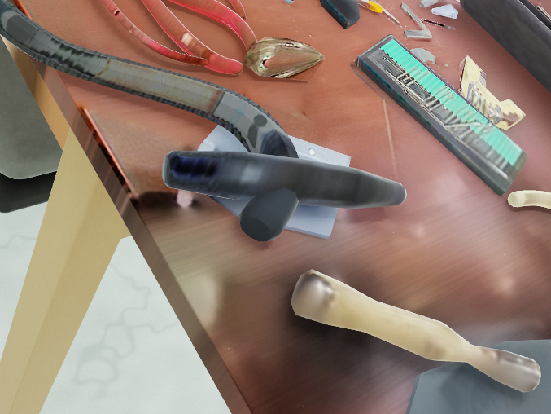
[INFO] real distance the black tool handle at (238,182) to the hose at (94,69): 10.6 cm
[INFO] camera-to-black tool handle at (238,182) distance: 36.9 cm
[INFO] farther from lens, the hose at (94,69) or the point at (393,48): the point at (393,48)
[INFO] more remote of the point at (184,171) and the green bur holder tray at (465,133): the green bur holder tray at (465,133)
[INFO] far object the point at (382,81) vs the point at (311,149): the point at (382,81)
[INFO] the black brush at (343,6) or the point at (377,322) in front: the point at (377,322)
